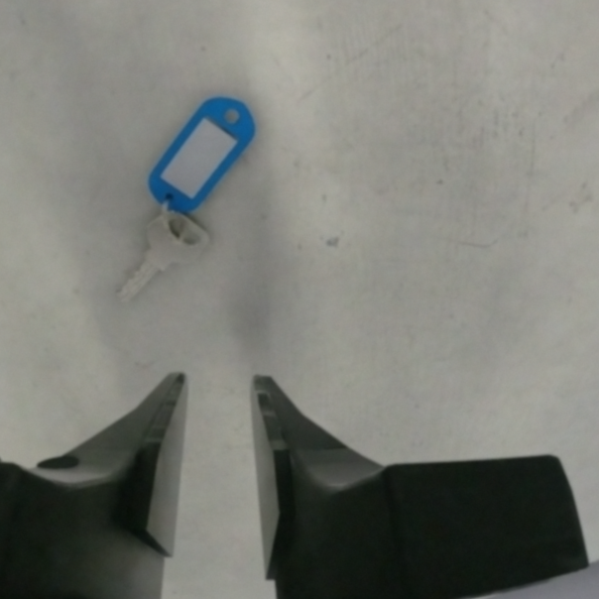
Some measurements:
Between the point at (466, 422) and the point at (370, 192), the one that comes first in depth is the point at (370, 192).
From the lens, the silver key at (157, 254) is about 7.1 in away.
The range from the camera to the blue keyring accessory at (213, 158) is 6.4 in.
The z-distance from the camera to the point at (450, 295) is 8.5 in.
The point at (230, 407) sits 9.4 in from the camera.
